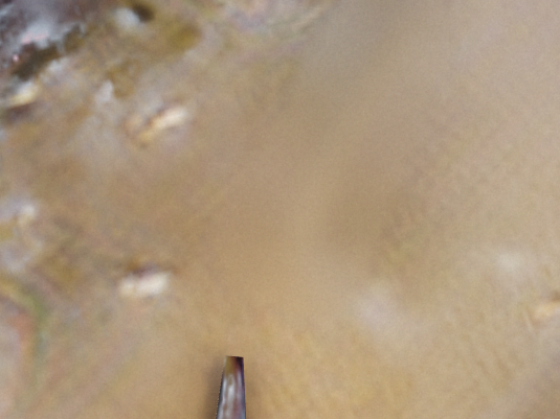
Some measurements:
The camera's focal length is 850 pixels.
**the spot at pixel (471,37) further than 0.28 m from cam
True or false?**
False

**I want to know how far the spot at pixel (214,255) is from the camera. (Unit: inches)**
Approx. 5.0 in

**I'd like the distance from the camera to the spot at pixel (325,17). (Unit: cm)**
Approx. 13.6 cm

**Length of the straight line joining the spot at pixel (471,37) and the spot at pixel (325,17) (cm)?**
Approx. 2.4 cm

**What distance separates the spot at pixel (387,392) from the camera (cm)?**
Approx. 12.2 cm

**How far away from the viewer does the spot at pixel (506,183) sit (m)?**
Approx. 0.130 m

